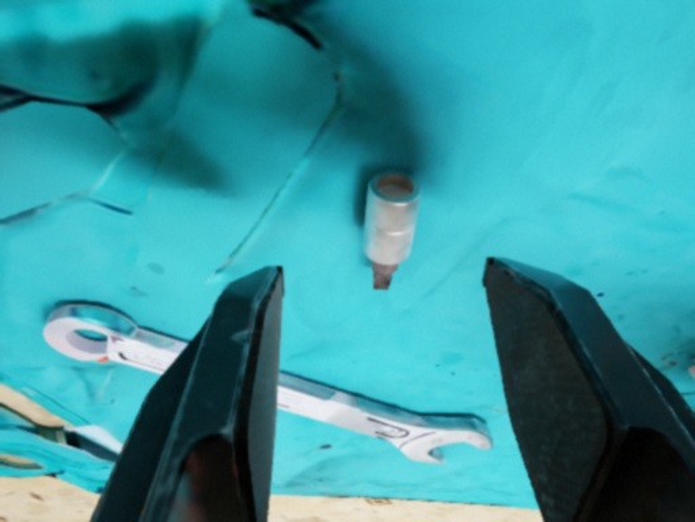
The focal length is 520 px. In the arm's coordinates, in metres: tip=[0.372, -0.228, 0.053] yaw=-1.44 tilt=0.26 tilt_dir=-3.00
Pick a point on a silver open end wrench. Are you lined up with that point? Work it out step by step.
Silver open end wrench: pixel (334, 408)
Going straight down, the gripper lands at: (377, 226)
Offset right in the picture ≈ -0.009 m
Offset up in the picture ≈ -0.098 m
Picture right, in the arm's axes = (cos(yaw), sin(yaw)) = (cos(-1.44), sin(-1.44)) = (0.130, -0.991)
Picture up, in the arm's axes = (-sin(yaw), cos(yaw)) = (0.991, 0.130)
Move = offset right · picture right + offset up · picture up = -0.009 · (0.130, -0.991) + (-0.098) · (0.991, 0.130) = (-0.098, -0.004) m
Goal = tip + move = (0.372, -0.228) + (-0.098, -0.004) = (0.274, -0.232) m
Distance to move = √((-0.098)² + (-0.004)²) = 0.098 m
Lined up (within 0.02 m)? 0.098 ≥ 0.02, so no
